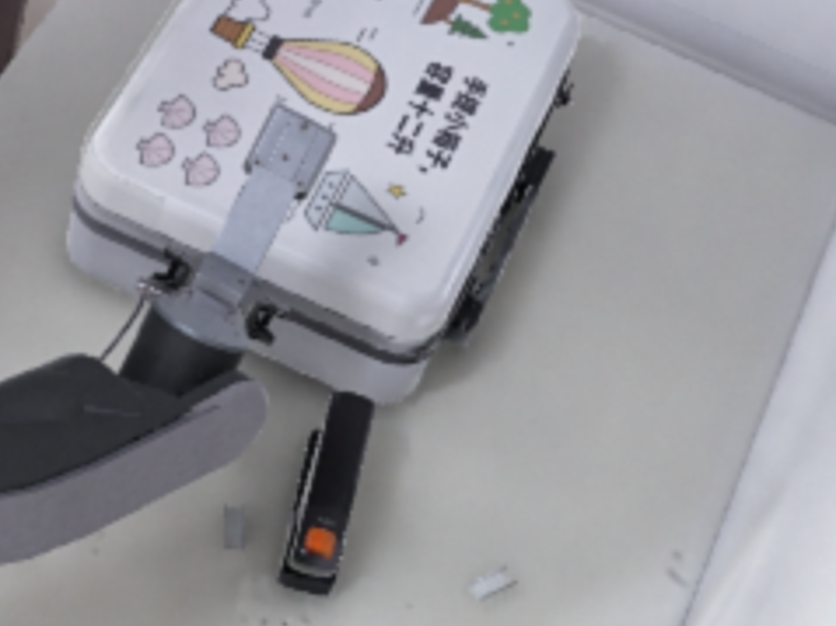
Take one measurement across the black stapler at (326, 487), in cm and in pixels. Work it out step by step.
True span ≈ 13.1 cm
Edge pixels: (303, 590), (349, 391)
Span in pixels = √((349 − 303)² + (590 − 391)²) = 204 px
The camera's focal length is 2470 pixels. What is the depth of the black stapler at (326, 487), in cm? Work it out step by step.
Depth = focal length × true span ÷ span in pixels = 2470 × 13.1 ÷ 204 = 158.6 cm
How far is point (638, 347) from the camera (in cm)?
175.6
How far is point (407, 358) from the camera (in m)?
1.631
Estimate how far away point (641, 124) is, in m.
1.897
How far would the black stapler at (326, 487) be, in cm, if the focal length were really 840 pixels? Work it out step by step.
Depth = focal length × true span ÷ span in pixels = 840 × 13.1 ÷ 204 = 53.9 cm
